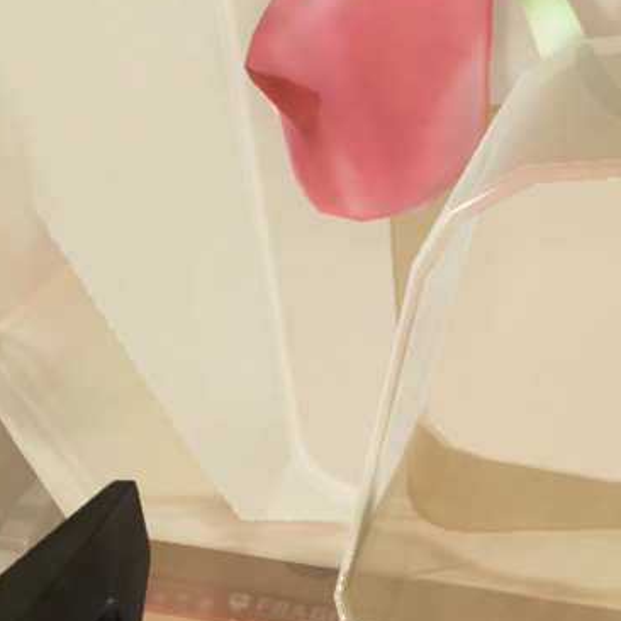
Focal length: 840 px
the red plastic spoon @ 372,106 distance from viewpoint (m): 0.124
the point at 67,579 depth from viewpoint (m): 0.085
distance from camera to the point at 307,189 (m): 0.127
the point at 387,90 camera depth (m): 0.124
